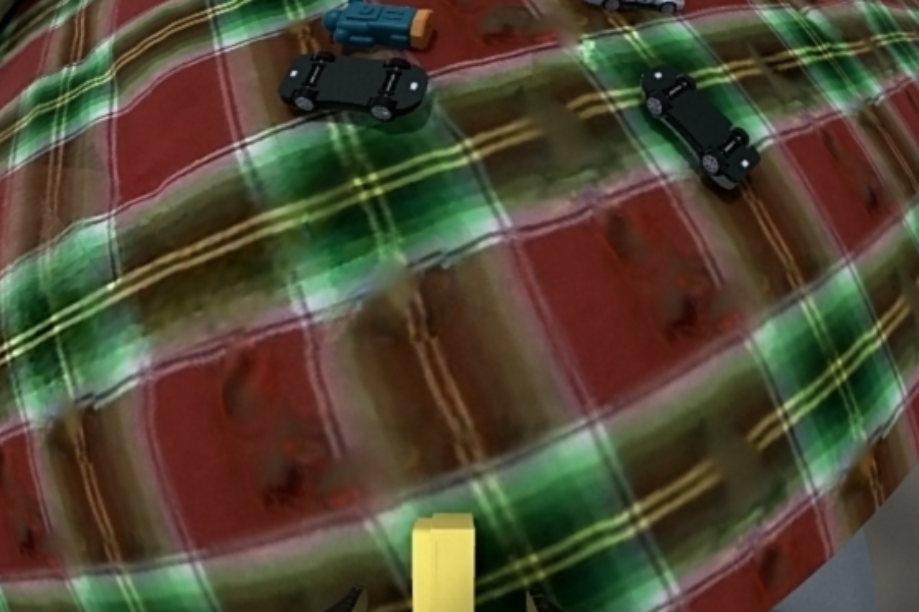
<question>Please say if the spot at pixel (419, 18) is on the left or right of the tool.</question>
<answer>left</answer>
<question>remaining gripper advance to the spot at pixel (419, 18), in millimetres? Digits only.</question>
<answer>38</answer>
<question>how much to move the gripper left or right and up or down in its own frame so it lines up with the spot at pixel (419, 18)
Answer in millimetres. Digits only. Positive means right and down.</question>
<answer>(-13, -222)</answer>
